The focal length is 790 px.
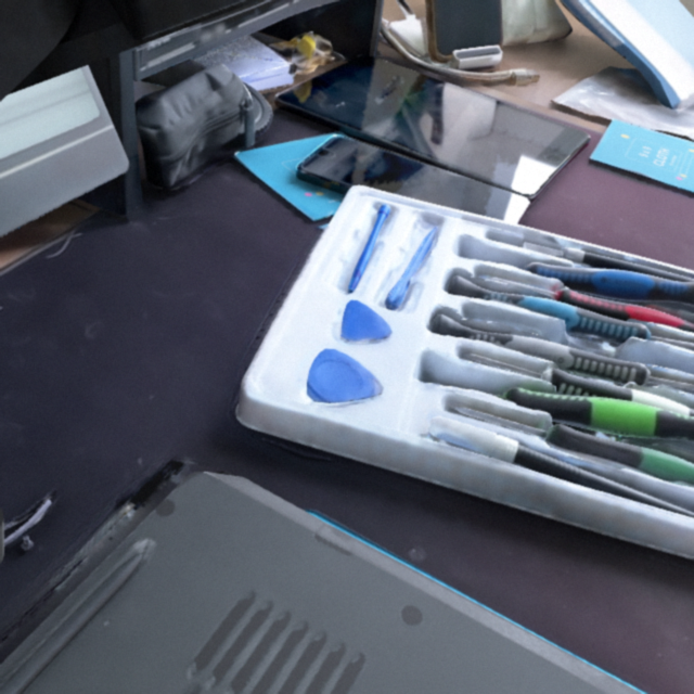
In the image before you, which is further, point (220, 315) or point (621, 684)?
point (220, 315)

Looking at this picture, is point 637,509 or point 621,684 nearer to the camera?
point 621,684

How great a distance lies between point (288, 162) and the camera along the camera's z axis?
50.9 cm

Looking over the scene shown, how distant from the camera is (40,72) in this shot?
0.453ft

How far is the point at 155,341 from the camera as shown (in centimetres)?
36.3

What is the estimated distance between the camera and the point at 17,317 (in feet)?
1.19

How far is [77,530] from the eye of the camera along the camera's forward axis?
0.28 m

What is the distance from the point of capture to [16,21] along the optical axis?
122 mm

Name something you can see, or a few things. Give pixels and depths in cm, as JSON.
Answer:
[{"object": "flat blue square", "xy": [678, 170], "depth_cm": 58.3}, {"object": "grey zip pouch", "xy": [206, 101], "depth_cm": 45.9}, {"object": "black tablet", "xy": [478, 136], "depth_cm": 56.9}]

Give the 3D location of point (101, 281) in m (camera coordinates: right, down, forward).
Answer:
(-0.122, -0.033, 0.391)

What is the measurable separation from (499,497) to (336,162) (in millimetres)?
271

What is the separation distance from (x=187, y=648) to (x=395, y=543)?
9.8cm

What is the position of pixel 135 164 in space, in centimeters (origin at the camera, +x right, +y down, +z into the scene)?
(-11.6, -10.0, 42.9)

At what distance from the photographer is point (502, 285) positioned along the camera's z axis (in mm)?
403

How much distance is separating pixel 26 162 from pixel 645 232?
38.7 centimetres

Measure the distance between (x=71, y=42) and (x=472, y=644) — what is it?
0.19 meters

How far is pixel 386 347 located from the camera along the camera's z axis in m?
0.35

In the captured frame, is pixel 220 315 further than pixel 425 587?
Yes
